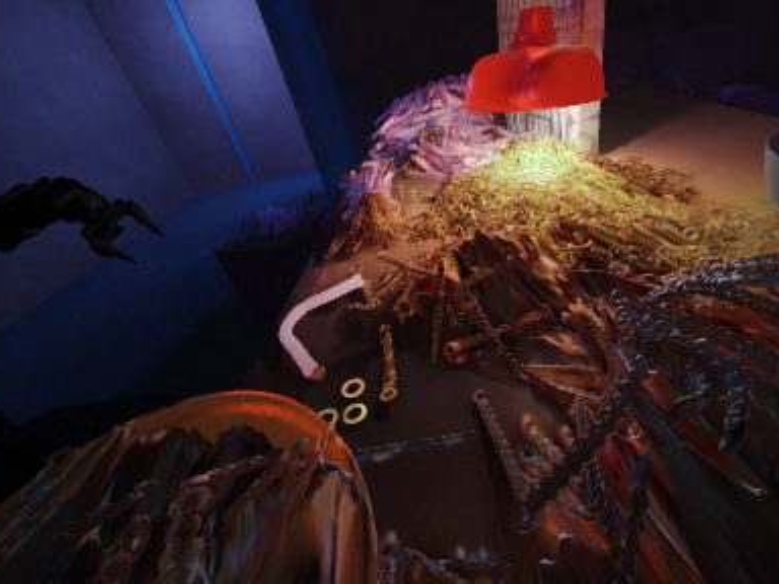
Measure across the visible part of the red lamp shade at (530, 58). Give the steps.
Actual span ≈ 21.0 cm
Opposite edges: (474, 64), (596, 53)
Span in pixels = √((596 - 474)² + (64 - 53)²) = 122 px
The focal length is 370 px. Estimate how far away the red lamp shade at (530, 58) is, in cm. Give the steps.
Depth = focal length · actual span / span in pixels = 370 · 21.0 / 122 = 63.7 cm
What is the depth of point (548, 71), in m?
0.614
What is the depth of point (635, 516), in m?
0.182
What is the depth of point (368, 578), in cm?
18.8
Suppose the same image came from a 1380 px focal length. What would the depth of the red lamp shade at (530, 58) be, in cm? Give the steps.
Depth = focal length · actual span / span in pixels = 1380 · 21.0 / 122 = 237.5 cm
